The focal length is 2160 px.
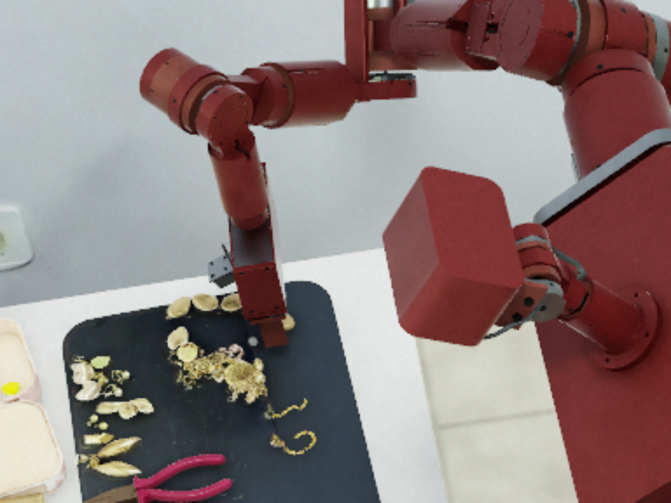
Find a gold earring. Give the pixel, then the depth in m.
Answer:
(133,406), 2.231 m

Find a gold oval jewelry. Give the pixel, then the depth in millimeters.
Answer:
[205, 299], 2317 millimeters

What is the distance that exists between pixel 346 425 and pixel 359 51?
384mm

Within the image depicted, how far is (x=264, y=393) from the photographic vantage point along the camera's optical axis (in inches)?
88.18

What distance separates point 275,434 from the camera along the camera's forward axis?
2206 millimetres

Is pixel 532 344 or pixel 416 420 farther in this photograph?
pixel 532 344

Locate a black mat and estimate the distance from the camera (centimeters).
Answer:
(292, 362), 226.4 centimeters

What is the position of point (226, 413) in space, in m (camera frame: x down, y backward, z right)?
(0.167, -2.227, -0.113)

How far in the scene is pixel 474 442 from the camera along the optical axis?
122.72 inches

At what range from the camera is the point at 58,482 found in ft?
7.254

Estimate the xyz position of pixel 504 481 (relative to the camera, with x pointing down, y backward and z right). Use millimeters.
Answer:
(326, -3071, 239)

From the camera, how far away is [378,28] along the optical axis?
2219 mm

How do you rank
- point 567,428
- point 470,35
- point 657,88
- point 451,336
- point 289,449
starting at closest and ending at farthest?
point 451,336, point 567,428, point 657,88, point 470,35, point 289,449

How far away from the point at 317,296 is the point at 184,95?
0.374 meters

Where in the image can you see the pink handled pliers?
[137,491]

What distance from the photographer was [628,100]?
1873 millimetres

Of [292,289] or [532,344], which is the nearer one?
[292,289]

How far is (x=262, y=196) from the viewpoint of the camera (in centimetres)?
210.4

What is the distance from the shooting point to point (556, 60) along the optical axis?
193.0cm

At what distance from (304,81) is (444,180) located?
567 mm

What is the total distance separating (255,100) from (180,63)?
0.094m

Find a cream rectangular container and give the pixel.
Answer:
(14, 453)
